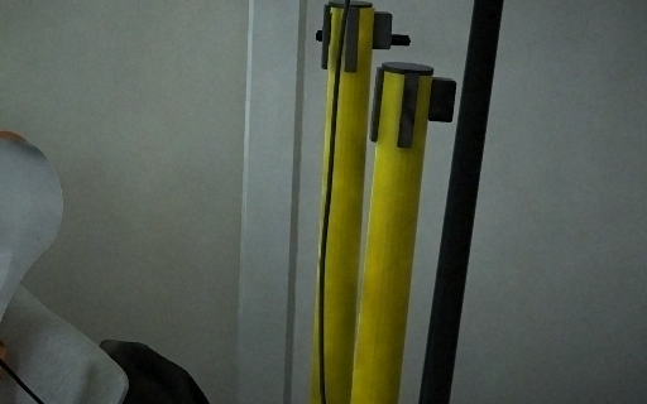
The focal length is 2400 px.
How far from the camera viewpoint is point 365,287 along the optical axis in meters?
3.10

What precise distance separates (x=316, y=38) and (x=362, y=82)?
506 mm

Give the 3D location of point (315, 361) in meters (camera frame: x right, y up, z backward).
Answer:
(-0.012, -0.242, -3.625)

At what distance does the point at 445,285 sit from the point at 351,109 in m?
1.63

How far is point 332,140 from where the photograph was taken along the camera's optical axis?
221.7 cm

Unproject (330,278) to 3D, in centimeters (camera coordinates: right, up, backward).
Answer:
(1.0, -11.4, -358.8)

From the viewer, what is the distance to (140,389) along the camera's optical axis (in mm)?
3546

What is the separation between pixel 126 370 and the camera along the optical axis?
11.734 ft

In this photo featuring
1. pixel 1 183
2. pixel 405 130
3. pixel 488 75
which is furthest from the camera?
pixel 405 130

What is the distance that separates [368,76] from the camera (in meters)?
3.55

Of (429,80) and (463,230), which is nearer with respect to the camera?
(463,230)

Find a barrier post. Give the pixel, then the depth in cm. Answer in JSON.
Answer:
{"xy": [389, 231], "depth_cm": 307.2}

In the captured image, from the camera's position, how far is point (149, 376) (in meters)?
3.52

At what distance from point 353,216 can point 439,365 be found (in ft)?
5.49

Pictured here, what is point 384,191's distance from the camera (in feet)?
10.06

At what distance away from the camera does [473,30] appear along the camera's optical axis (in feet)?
6.56

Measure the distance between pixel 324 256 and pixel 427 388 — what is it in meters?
0.35

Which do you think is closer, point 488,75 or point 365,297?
point 488,75
